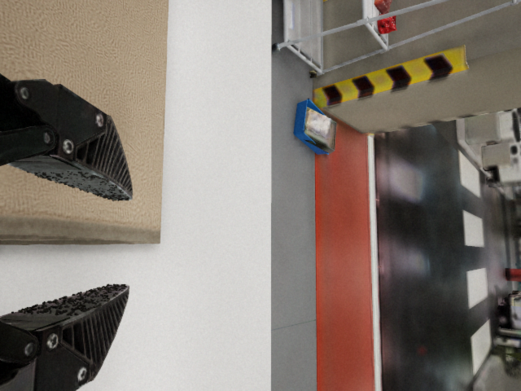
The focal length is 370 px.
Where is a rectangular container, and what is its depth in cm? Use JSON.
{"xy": [318, 138], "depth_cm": 202.7}
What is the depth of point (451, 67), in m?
1.739
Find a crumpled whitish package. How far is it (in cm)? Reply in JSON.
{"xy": [323, 121], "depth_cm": 203.2}
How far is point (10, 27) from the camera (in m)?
0.214
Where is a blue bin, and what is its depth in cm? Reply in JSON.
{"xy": [300, 125], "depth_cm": 196.3}
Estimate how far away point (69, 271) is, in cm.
24.9
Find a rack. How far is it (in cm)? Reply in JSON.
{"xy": [292, 22], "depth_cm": 191.7}
